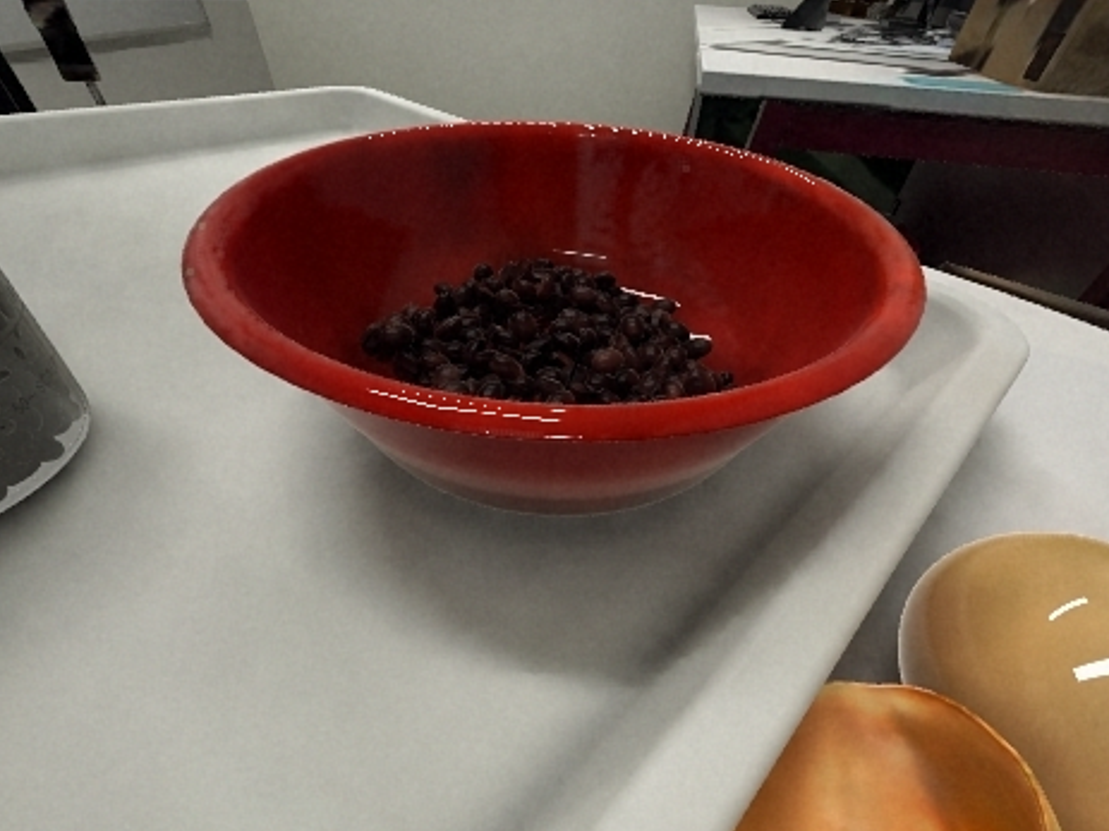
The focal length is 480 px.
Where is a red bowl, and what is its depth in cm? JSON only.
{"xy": [338, 240], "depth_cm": 14.3}
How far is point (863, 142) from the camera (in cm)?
71.7
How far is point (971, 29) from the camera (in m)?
0.85
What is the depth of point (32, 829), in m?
0.08
